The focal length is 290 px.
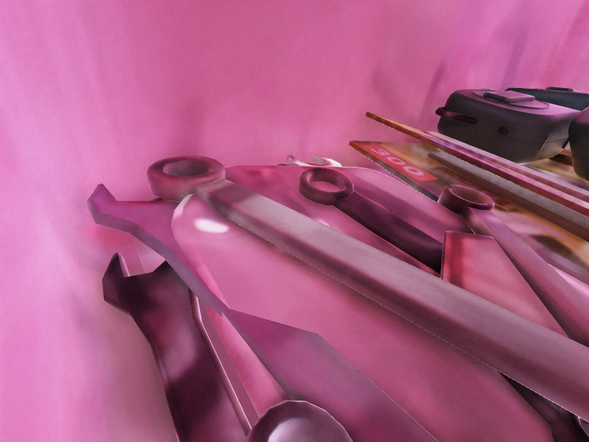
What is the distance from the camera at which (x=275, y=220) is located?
7.5 cm

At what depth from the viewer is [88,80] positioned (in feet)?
0.304

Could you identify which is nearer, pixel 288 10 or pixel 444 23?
pixel 288 10

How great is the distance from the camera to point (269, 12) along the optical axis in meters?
0.119

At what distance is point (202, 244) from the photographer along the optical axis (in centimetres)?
7.2

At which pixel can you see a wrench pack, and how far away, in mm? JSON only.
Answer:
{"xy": [528, 175], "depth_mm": 143}

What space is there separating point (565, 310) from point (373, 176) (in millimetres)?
72

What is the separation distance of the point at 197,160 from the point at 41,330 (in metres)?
0.071

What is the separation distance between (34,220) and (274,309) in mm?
53

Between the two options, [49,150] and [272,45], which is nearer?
[49,150]

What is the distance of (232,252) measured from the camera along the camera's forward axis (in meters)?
0.071

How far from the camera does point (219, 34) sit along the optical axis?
0.112 meters

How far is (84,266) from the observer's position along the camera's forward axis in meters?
0.079

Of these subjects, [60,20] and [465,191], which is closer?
[60,20]

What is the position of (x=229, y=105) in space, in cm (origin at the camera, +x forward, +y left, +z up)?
(12.7, 2.8, 5.0)

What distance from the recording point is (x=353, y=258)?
0.064 meters

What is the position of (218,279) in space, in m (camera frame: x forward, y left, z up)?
(0.064, 0.017, -0.013)

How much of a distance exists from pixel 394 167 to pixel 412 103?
9.0 cm
